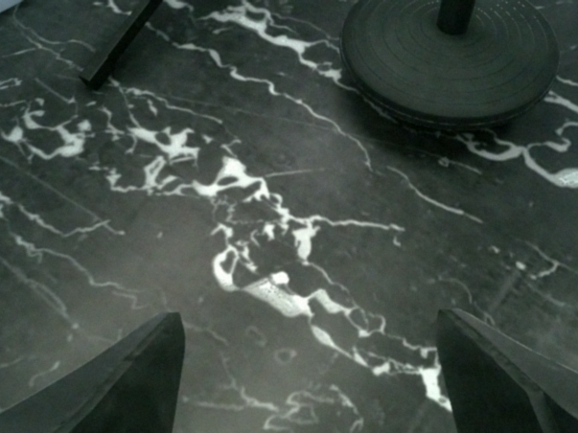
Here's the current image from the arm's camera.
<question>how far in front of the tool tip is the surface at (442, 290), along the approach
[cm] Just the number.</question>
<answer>7.5</answer>
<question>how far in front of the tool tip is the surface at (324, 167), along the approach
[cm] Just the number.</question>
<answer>14.3</answer>
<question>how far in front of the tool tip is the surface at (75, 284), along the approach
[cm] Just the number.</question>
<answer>7.7</answer>
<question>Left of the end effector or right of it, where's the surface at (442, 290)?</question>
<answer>right</answer>
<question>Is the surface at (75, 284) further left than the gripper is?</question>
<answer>yes</answer>
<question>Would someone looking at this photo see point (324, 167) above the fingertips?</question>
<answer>yes</answer>
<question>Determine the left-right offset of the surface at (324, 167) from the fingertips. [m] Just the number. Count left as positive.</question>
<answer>-0.013</answer>
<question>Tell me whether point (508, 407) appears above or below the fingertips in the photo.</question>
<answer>below</answer>
